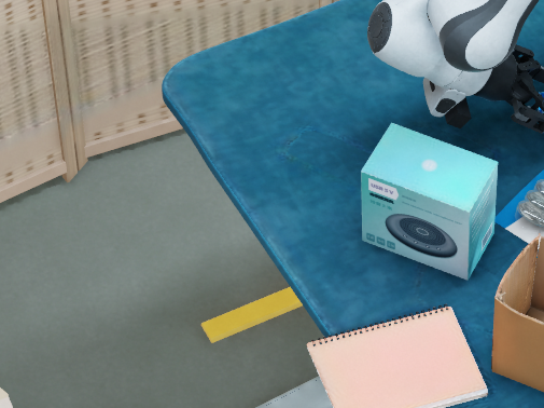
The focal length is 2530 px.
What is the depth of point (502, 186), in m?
3.589
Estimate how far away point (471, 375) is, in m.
3.362
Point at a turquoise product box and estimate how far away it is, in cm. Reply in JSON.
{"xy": [445, 220], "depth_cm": 339.5}
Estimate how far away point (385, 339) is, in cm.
339.4
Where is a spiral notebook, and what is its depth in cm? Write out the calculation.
Pixel: (414, 375)
Endpoints: (324, 388), (469, 349)
Size in pixels = sqrt((469 - 324)^2 + (388 - 349)^2) = 150 px
Actual size ≈ 20.3 cm
Depth = focal length * actual size / size in pixels = 2530 * 20.3 / 150 = 342.4 cm
